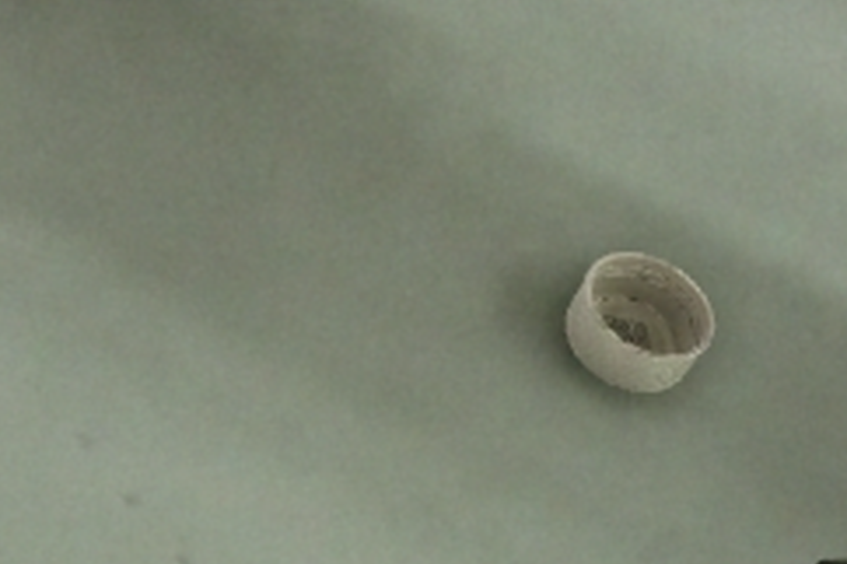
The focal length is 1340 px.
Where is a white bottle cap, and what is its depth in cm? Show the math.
Position in the image: (621, 313)
Edges: (581, 284), (695, 360)
Apparent size = √((695 − 581)² + (360 − 284)²) = 137 px
True size ≈ 2.9 cm
Depth = focal length × true size / apparent size = 1340 × 2.9 / 137 = 28.4 cm
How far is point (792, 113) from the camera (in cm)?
37.5
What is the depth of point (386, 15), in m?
0.361
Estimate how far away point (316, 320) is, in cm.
28.7
